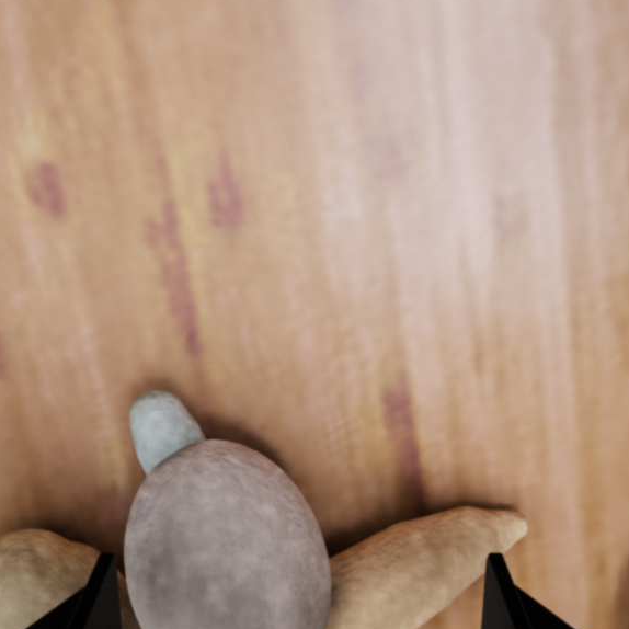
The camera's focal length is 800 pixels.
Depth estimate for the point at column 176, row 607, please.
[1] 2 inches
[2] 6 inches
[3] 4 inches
[2] 6 inches
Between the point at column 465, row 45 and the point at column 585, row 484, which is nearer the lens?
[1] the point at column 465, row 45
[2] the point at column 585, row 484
[1] the point at column 465, row 45
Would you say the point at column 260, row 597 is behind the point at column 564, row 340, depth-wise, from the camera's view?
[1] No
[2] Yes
[1] No
